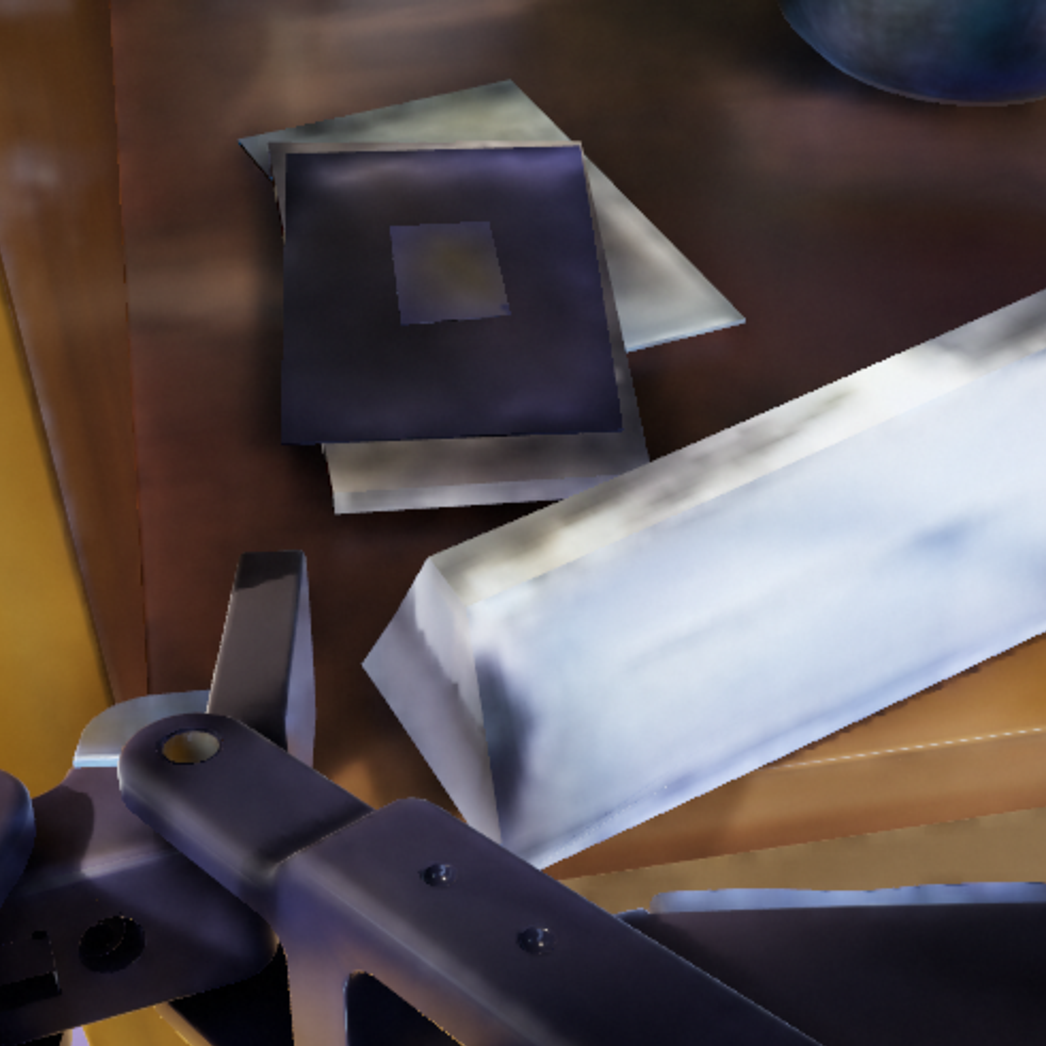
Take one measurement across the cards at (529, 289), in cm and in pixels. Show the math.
Actual size ≈ 7.3 cm
Edges: (283, 325), (694, 266)
Apparent size = sqrt((694 - 283)^2 + (325 - 266)^2) = 415 px
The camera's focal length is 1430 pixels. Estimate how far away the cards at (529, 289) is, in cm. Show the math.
Distance = focal length * actual size / apparent size = 1430 * 7.3 / 415 = 25.2 cm
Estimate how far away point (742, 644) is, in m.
0.168
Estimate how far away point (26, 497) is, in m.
0.126
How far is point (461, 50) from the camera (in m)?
0.310
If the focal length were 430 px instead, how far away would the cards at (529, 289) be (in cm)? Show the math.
Distance = focal length * actual size / apparent size = 430 * 7.3 / 415 = 7.6 cm
